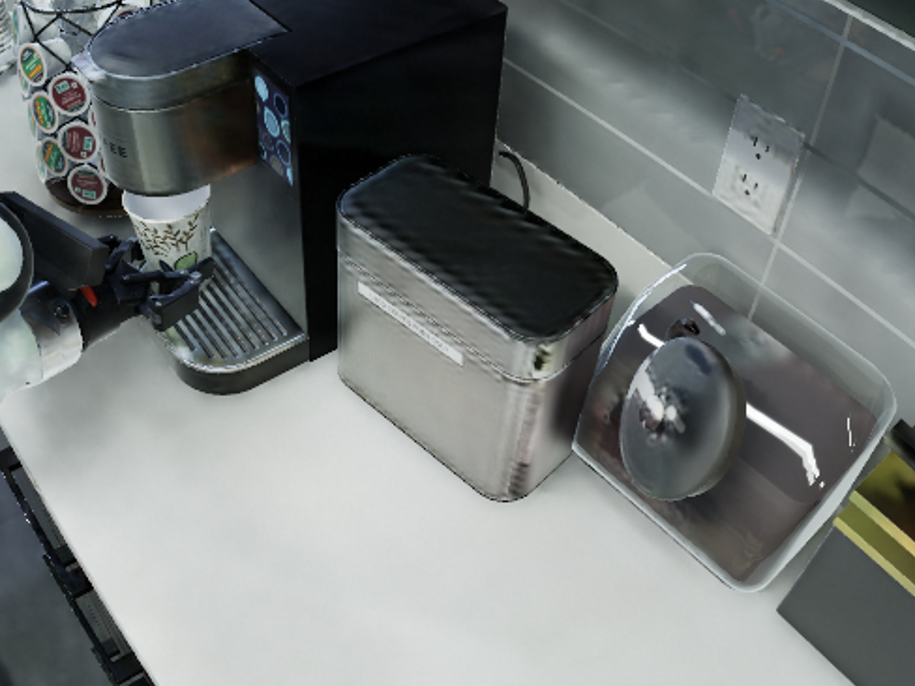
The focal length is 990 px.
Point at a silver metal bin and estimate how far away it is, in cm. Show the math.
Pixel: (452, 353)
Endpoints: (337, 247), (582, 400)
Size in the image = √((582 - 337)² + (400 - 247)²) = 289 px
Actual size ≈ 24.8 cm
Distance = focal length · actual size / size in the image = 990 · 24.8 / 289 = 85.0 cm
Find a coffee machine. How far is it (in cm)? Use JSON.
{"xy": [420, 51], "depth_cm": 81.9}
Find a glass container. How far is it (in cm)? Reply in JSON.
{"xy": [739, 529], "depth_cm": 73.5}
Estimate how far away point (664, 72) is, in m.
0.829
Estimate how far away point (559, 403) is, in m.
0.797
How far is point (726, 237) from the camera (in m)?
0.849
